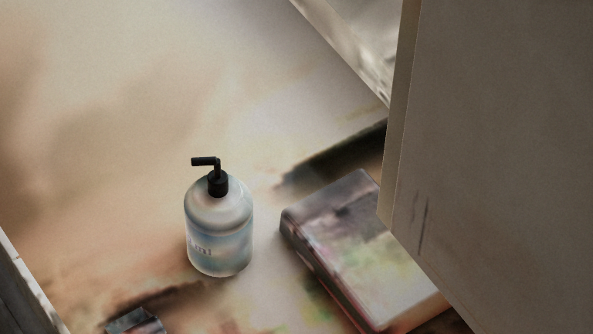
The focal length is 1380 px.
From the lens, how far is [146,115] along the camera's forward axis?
5.863ft

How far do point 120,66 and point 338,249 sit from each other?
431 millimetres

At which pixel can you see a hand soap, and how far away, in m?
(215, 221), 1.556 m

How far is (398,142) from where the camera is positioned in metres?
1.146

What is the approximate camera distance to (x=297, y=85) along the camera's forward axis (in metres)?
1.828

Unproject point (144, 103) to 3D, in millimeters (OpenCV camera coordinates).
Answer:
(-199, -83, 1800)

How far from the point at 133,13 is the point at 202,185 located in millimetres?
420

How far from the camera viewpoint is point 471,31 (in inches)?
37.21

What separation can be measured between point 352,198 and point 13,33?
54.6 cm

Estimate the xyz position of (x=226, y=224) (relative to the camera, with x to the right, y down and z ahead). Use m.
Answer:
(-0.079, 0.065, 1.559)

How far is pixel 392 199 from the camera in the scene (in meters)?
1.204

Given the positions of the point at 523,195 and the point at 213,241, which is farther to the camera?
the point at 213,241

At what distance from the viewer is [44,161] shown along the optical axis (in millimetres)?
1735

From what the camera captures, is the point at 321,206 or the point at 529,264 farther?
the point at 321,206

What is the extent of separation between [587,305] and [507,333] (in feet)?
0.449

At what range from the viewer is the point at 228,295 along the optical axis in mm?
1619

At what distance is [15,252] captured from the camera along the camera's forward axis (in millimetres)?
1649
